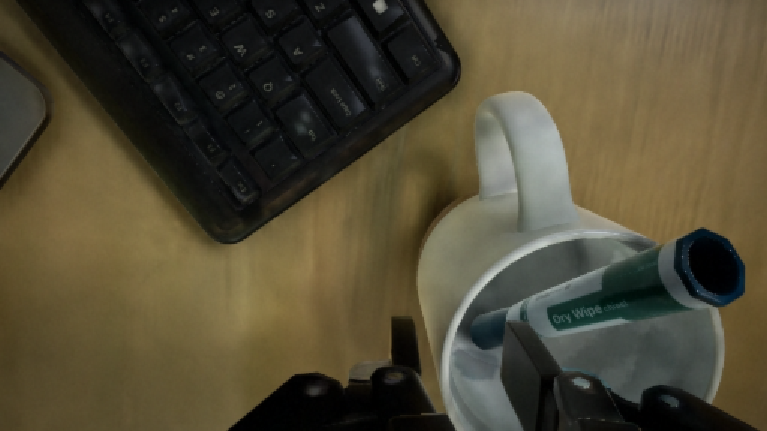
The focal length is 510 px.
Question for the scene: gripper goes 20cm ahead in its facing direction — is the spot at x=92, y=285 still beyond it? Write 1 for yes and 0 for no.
0
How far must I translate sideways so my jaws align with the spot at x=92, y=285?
17.4cm to the left.
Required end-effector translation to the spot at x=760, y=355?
18.7cm to the right, 5.7cm down, 10.2cm forward.
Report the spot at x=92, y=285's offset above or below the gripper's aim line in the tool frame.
1.2cm down.
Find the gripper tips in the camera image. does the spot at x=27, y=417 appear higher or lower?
Lower.
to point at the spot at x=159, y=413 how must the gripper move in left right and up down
14.7cm to the left, 8.7cm down.
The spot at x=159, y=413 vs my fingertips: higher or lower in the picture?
Lower.
